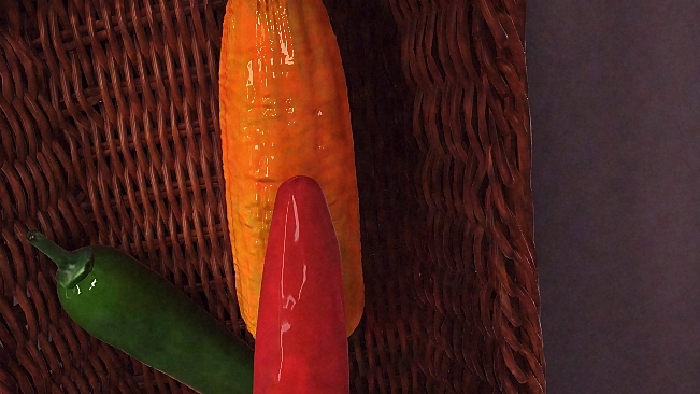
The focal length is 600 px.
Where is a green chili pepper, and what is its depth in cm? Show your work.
Position in the image: (139, 329)
Opposite edges: (125, 353), (168, 281)
Size in pixels = √((168 - 125)² + (353 - 281)²) = 84 px
Real size ≈ 3.1 cm
Depth = focal length × real size / size in pixels = 600 × 3.1 / 84 = 22.1 cm
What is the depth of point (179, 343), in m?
0.227
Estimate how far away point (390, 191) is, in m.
0.233
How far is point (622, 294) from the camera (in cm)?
26.4
